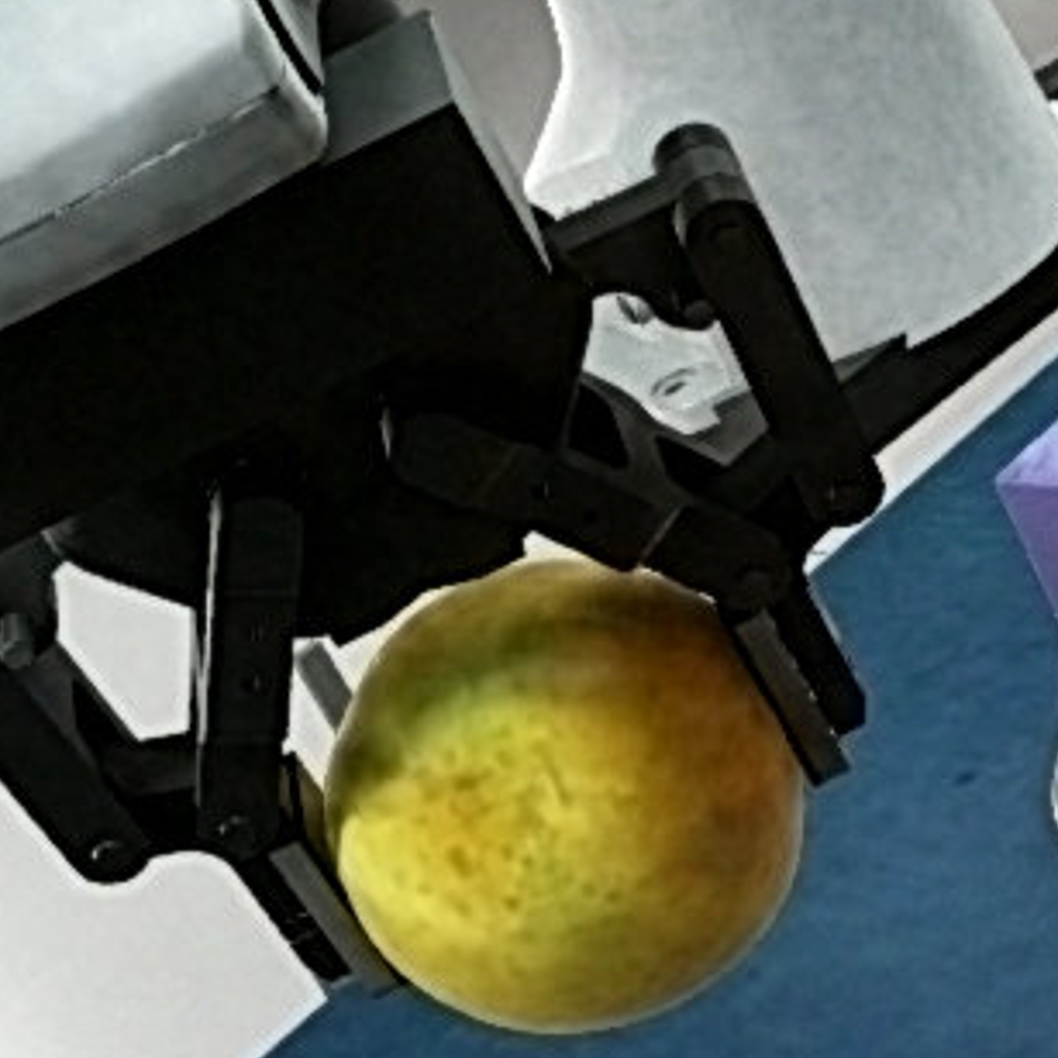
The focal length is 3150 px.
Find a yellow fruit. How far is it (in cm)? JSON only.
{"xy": [504, 859], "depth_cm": 47.0}
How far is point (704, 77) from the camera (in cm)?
94.3
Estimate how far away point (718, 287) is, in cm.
43.7
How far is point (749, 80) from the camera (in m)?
0.941
